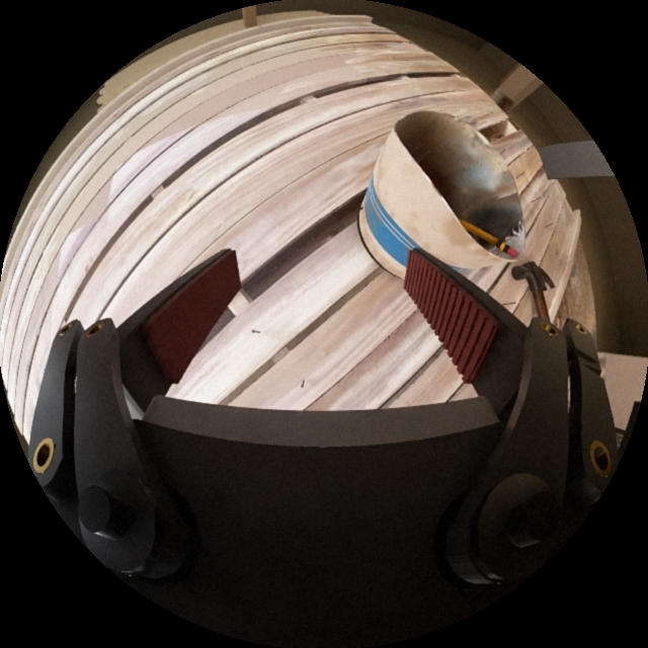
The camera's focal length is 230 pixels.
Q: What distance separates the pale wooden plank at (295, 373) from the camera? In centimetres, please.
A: Its depth is about 27.3 centimetres.
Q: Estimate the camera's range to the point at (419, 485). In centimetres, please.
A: Somewhere near 1.8 centimetres.
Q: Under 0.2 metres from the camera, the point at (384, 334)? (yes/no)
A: No
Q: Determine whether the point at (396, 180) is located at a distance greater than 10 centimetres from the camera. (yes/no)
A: Yes
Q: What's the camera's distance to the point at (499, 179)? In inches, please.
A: Roughly 6.4 inches.
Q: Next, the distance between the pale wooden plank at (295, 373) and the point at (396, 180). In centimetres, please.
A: About 23.4 centimetres, straight-line.
